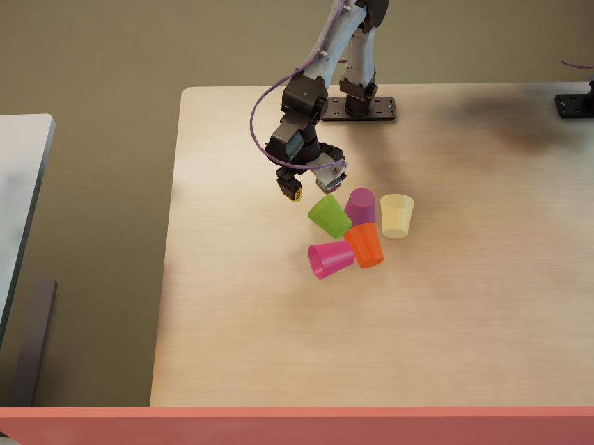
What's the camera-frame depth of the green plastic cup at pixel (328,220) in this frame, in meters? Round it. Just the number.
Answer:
1.4
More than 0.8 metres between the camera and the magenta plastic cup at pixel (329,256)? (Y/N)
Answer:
Y
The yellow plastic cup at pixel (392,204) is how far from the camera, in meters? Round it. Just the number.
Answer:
1.4
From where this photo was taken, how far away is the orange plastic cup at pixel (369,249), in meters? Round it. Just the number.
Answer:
1.4
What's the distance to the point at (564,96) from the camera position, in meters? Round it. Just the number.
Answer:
1.7
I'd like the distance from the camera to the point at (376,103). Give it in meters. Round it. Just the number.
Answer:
1.7
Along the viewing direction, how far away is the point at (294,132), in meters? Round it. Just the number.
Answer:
1.2
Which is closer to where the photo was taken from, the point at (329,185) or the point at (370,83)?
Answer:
point at (329,185)
